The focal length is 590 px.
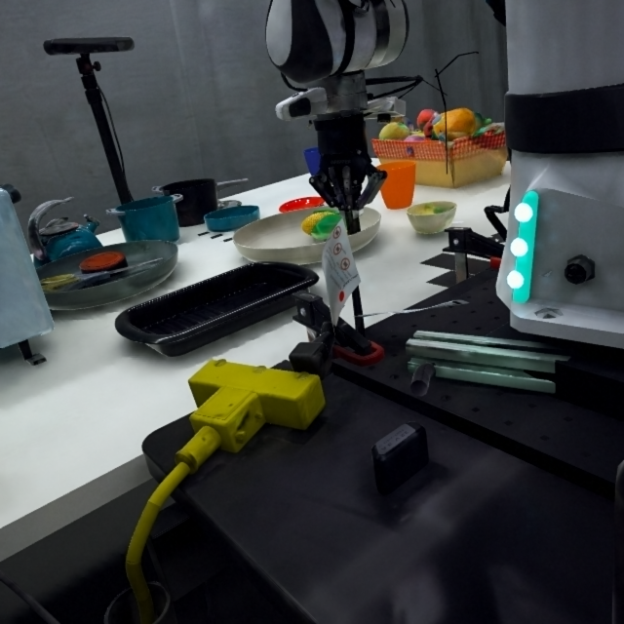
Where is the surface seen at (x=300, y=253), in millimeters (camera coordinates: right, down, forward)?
(-17, -87, 875)

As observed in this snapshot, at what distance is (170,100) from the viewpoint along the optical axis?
1.674 m

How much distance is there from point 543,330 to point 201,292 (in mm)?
520

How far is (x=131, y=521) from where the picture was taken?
1587 mm

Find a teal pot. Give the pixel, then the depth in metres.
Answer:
(147,223), 1.114 metres

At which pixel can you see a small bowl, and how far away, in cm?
(444,216), 92.2 cm

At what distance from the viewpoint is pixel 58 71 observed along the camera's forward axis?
4.841 ft

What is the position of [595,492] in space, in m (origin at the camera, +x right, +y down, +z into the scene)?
(0.155, 0.099, 0.323)

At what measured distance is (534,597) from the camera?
270 millimetres

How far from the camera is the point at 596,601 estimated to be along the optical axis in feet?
0.864

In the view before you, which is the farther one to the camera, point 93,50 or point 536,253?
point 93,50

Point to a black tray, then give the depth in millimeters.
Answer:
(170, 314), 777 millimeters

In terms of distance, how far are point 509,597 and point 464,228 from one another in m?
0.449

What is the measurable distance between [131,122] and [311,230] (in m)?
0.880

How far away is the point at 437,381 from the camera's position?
43.5 cm

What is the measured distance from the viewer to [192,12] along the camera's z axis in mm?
1662

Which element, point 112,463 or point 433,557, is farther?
point 112,463

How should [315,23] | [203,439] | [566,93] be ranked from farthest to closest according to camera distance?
1. [315,23]
2. [203,439]
3. [566,93]

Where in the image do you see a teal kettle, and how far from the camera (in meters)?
(47,252), 1.038 meters

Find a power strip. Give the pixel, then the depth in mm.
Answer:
(245, 404), 421 mm

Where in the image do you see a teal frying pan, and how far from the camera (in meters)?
(234,221), 1.167 meters

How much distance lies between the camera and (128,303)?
2.832ft

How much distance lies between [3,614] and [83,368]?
3.370ft
